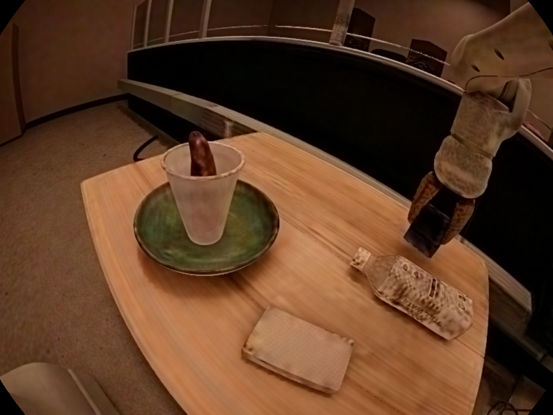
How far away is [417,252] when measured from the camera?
37.7cm

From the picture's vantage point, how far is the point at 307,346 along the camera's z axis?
0.648ft

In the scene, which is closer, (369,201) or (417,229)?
(417,229)

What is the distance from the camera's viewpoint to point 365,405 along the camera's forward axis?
162 millimetres

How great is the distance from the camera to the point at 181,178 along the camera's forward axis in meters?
0.210

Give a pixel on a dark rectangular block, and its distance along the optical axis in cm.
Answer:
(421,227), 30.0 cm

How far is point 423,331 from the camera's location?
241mm

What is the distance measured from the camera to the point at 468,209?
0.250m

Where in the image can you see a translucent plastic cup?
(199, 205)

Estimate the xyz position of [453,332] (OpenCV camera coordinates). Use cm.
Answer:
(24.7, 17.4, 20.8)

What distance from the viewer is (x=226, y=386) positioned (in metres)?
0.169

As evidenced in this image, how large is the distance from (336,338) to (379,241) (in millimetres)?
235

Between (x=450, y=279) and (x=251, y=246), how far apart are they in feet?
1.246

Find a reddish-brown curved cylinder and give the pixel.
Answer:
[203, 160]

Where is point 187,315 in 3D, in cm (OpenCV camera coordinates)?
(-10.3, 12.5, 22.4)

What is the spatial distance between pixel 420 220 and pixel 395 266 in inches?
4.37

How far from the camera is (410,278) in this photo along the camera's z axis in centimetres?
24.8

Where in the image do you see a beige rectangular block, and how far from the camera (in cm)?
(276,330), 20.9 cm

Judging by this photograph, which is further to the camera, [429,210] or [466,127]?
[429,210]

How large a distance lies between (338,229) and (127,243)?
356mm

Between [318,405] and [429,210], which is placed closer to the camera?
[318,405]
